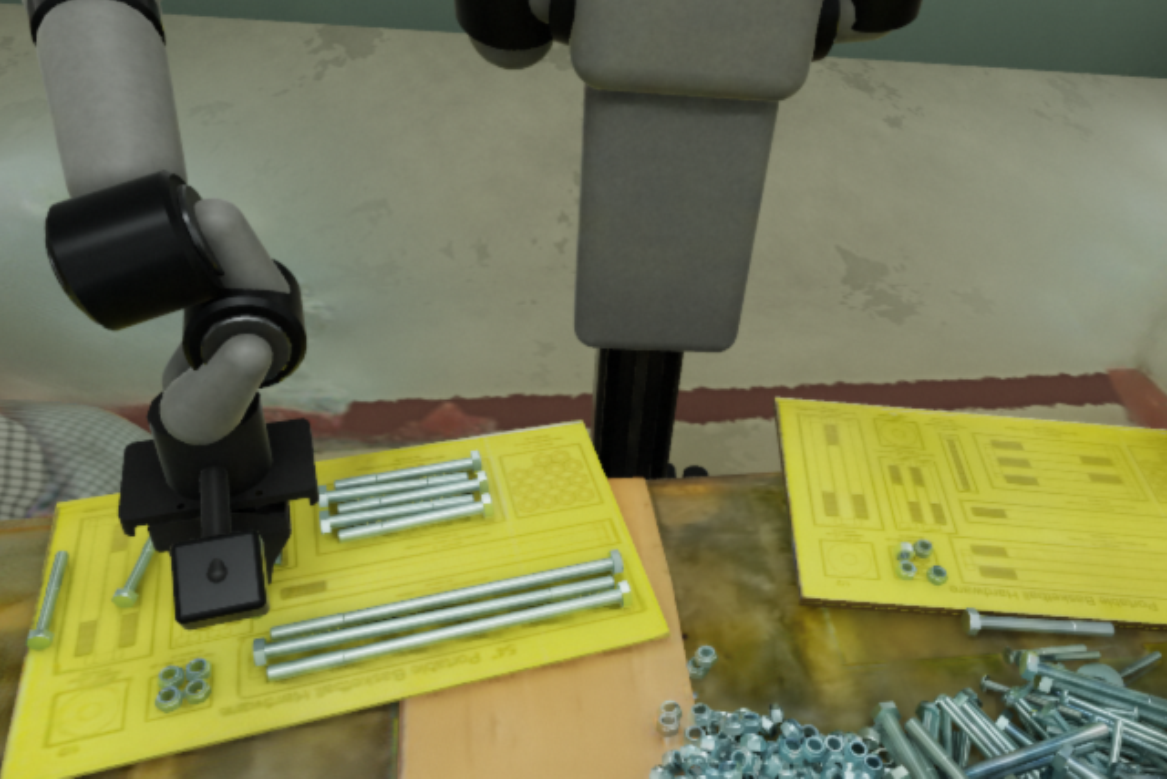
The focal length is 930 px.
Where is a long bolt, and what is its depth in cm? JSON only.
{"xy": [407, 624], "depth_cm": 58.9}
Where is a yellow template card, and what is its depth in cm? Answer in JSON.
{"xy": [1094, 553], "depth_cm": 70.6}
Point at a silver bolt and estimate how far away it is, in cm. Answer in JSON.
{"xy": [932, 750], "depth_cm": 54.2}
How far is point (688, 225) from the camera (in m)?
0.868
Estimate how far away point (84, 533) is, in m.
0.639
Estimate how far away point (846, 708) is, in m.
0.592
